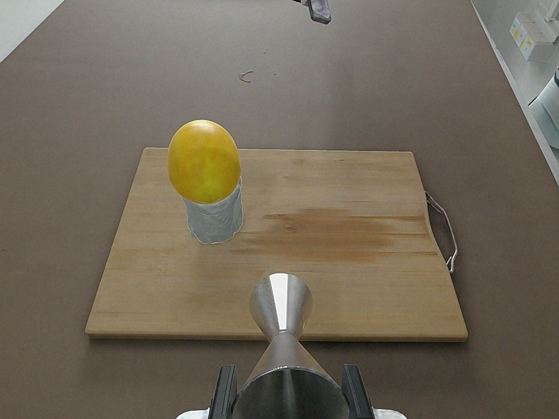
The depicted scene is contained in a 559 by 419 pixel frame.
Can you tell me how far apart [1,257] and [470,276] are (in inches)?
18.43

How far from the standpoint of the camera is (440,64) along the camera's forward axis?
0.68 m

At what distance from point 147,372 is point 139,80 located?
1.471 ft

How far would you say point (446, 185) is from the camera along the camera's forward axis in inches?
19.66

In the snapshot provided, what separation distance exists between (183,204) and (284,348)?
11.60 inches

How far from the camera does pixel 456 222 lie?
461 millimetres

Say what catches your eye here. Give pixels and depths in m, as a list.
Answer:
- yellow lemon [204, 146]: 0.344 m
- silver metal jigger [285, 372]: 0.212 m

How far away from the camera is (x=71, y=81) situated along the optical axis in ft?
2.06

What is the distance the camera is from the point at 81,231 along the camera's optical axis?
44.4cm

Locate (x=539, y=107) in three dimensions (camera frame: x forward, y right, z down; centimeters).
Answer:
(70.2, 43.6, -17.0)

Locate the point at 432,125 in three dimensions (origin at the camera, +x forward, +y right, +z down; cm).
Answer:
(57.6, 21.0, -11.6)

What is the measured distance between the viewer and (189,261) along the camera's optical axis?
0.41m

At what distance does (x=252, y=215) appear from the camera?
1.459ft

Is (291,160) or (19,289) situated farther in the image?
(291,160)

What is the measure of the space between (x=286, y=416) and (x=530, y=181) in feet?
1.49

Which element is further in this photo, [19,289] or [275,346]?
[19,289]

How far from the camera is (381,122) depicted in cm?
57.7

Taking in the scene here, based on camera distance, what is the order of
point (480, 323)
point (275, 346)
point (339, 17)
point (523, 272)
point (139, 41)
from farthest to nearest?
point (339, 17)
point (139, 41)
point (523, 272)
point (480, 323)
point (275, 346)
